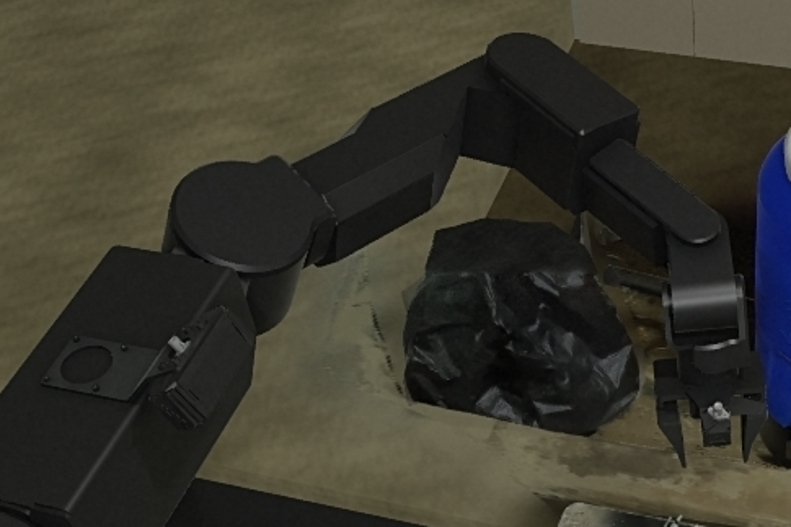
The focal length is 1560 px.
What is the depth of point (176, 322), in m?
1.21
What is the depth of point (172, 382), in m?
1.09
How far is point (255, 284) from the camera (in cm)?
129.4
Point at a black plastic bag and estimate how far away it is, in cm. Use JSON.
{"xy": [503, 354], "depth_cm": 184.9}
